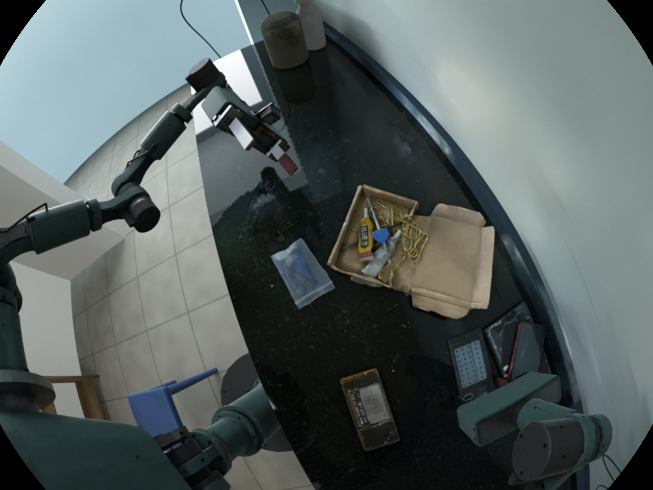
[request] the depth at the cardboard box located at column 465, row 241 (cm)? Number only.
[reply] 44.4
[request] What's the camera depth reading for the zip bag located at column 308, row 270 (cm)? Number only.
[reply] 48.3
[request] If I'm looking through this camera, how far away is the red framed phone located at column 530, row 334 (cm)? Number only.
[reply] 37.7
